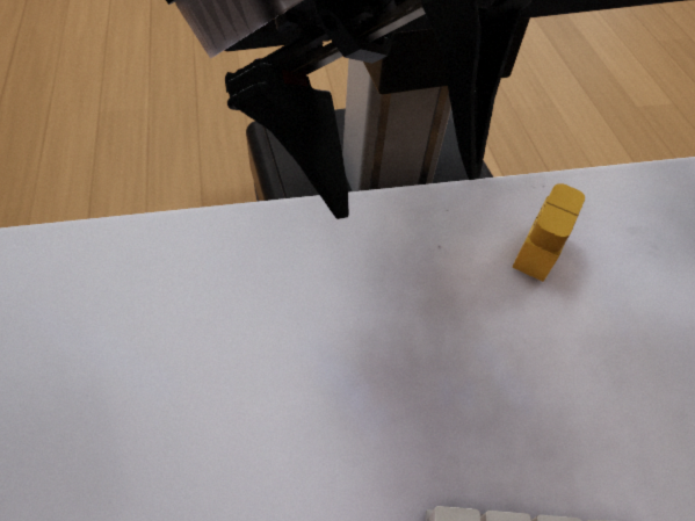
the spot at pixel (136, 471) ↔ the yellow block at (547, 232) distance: 34.7 centimetres
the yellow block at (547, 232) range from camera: 43.2 centimetres
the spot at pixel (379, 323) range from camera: 43.9 centimetres
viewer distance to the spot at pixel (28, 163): 154.5 centimetres
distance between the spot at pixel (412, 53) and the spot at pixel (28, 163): 125.4 centimetres
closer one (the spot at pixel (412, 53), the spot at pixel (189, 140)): the spot at pixel (412, 53)
